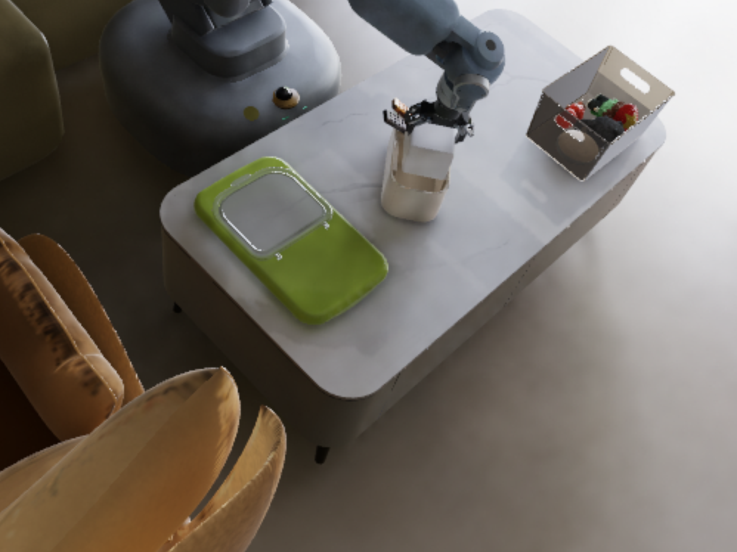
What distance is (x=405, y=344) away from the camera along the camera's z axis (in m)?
1.490

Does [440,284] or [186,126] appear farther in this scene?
[186,126]

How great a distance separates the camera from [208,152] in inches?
75.04

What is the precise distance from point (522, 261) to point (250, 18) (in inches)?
35.85

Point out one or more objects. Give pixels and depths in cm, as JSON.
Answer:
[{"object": "green box lid", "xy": [265, 191], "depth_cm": 158.3}, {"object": "smoky grey storage box", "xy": [588, 78], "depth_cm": 192.9}]

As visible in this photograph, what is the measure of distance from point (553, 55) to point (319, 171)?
2.535ft

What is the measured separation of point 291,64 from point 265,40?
4.08 inches

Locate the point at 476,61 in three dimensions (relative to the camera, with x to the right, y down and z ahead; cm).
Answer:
(16.8, -33.5, 124.1)

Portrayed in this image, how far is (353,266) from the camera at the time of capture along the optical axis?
152.9 cm

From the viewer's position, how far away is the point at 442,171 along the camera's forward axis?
156.4 centimetres

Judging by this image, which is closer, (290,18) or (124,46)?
(124,46)

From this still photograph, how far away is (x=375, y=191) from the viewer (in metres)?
1.686

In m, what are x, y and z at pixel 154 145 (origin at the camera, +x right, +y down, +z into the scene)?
(-0.531, -0.324, 1.969)

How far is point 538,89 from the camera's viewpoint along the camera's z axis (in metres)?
1.971

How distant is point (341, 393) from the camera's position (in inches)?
55.48

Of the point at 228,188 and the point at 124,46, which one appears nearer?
the point at 228,188

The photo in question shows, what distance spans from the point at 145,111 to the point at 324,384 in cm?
88.7

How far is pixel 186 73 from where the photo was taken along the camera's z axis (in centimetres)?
191.6
